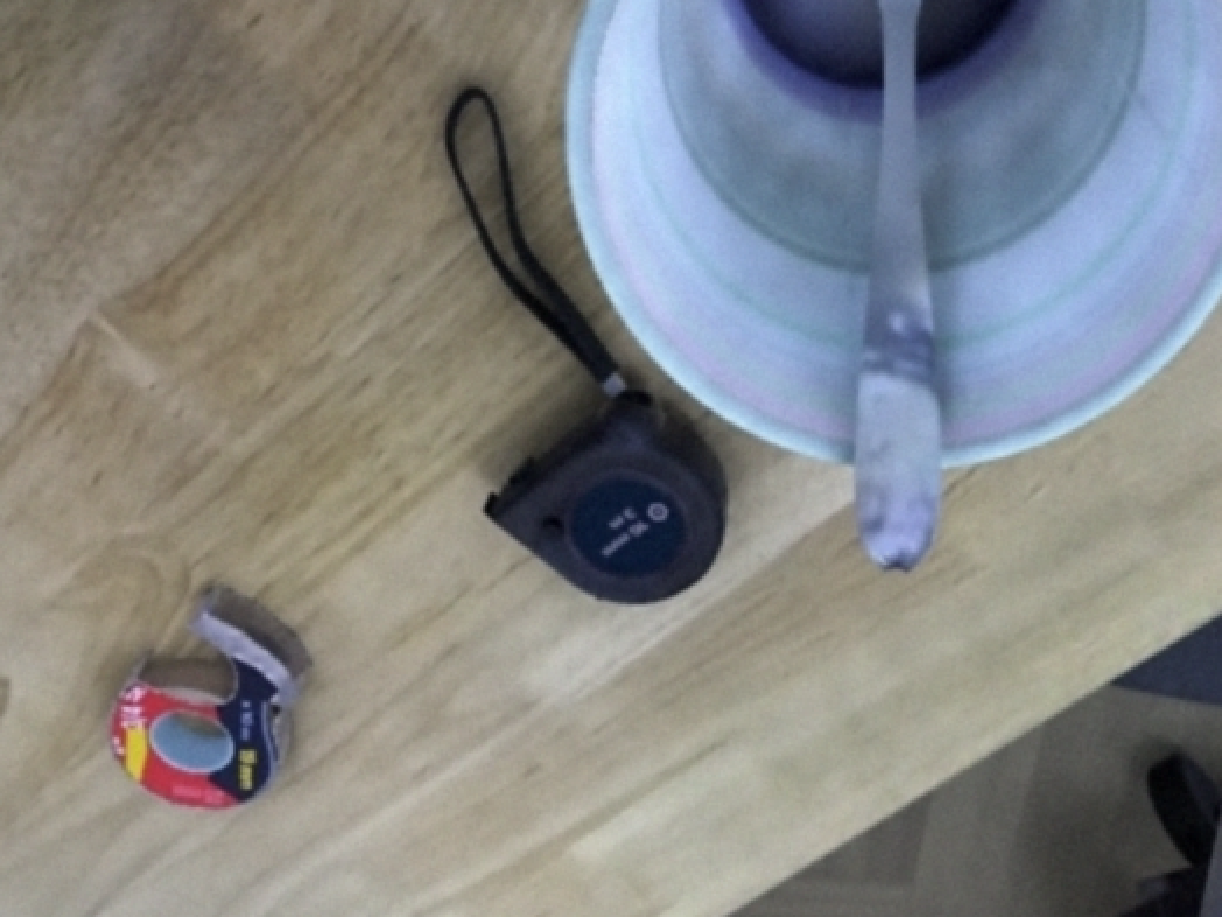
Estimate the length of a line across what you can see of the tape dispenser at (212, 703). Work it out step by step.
Actual size ~ 6.0 cm
Edge pixels: (137, 660), (287, 746)
Size in the image = sqrt((287 - 137)**2 + (746 - 660)**2) = 173 px
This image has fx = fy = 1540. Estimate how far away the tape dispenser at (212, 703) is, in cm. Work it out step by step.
Distance from the camera = focal length * actual size / size in the image = 1540 * 6.0 / 173 = 53.4 cm
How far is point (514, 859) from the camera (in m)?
0.617
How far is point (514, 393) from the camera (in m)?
0.487
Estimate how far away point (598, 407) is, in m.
0.490
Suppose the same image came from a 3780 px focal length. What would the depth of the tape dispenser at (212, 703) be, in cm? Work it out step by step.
Distance from the camera = focal length * actual size / size in the image = 3780 * 6.0 / 173 = 131.1 cm
